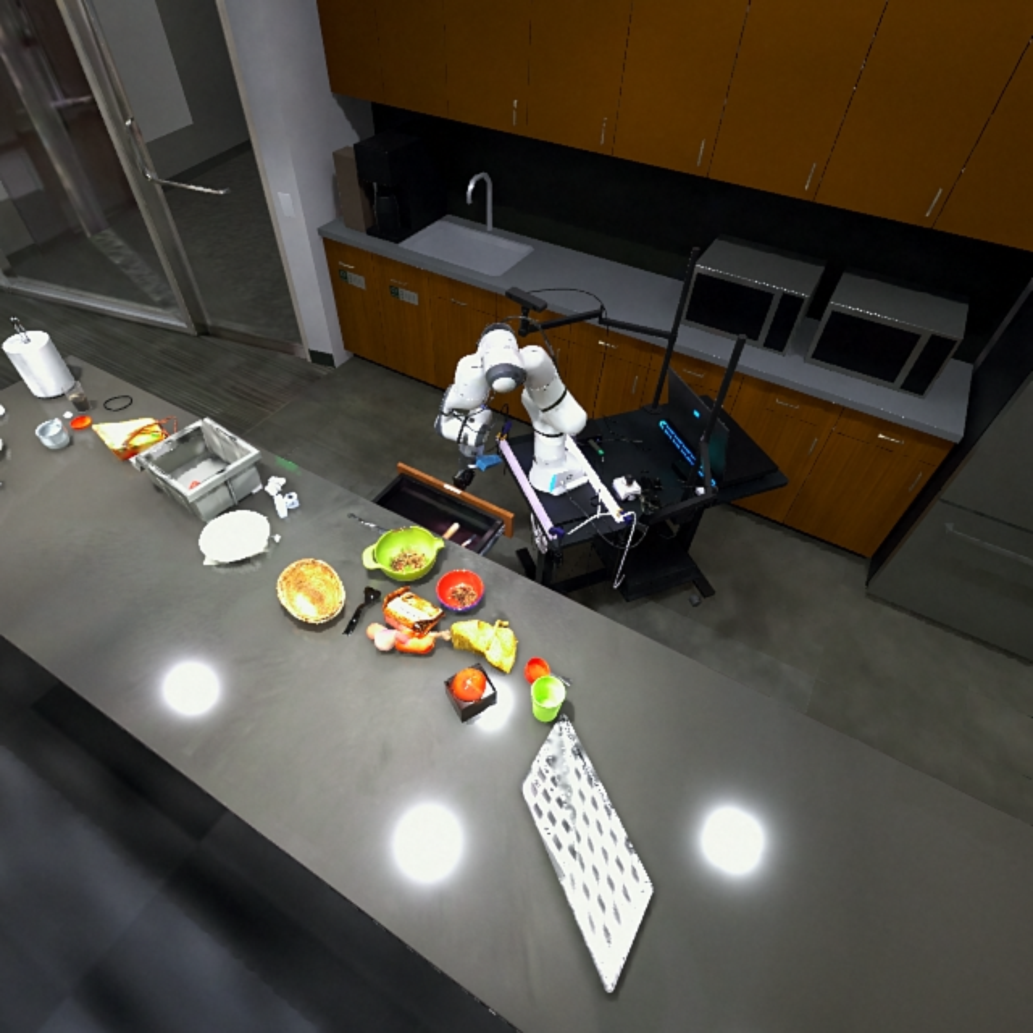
Is the breadth of the gray storage bin near (234, 480) smaller than 20 cm? Write 1 for yes and 0 for no.
0
Camera distance of the white plate near (238, 531)? Report lengths in centimetres.
203
Estimate how far the white plate near (238, 531) lies from the coffee machine near (388, 168) in the physical scene. Report lengths in centimetres.
220
